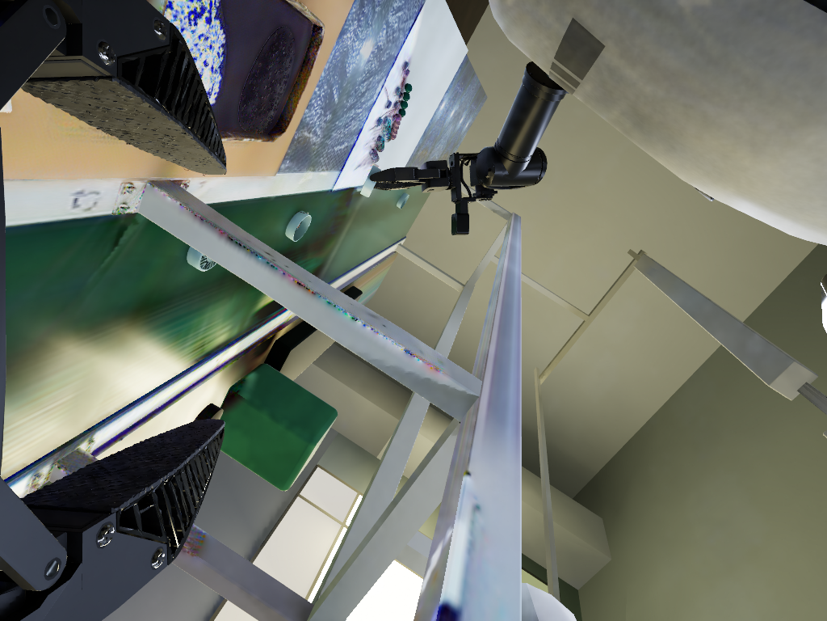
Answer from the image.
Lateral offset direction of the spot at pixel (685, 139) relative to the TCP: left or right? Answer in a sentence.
Relative to the end effector, the spot at pixel (685, 139) falls on the right.
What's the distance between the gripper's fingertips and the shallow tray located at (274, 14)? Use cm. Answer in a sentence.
The shallow tray located at (274, 14) sits 44.4 centimeters from the gripper's fingertips.
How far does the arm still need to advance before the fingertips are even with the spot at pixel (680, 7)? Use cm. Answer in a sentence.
The approach-axis offset between the TCP and the spot at pixel (680, 7) is 4.4 centimeters.
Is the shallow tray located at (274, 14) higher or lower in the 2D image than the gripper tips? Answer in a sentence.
In the 2D image, the shallow tray located at (274, 14) appears higher than the gripper tips.
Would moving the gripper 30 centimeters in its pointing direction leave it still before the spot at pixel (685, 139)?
no
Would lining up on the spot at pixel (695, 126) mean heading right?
yes
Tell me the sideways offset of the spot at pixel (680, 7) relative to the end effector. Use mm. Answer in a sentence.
The arm's lateral step to align the jaws with the spot at pixel (680, 7) is 197 millimeters to the right.
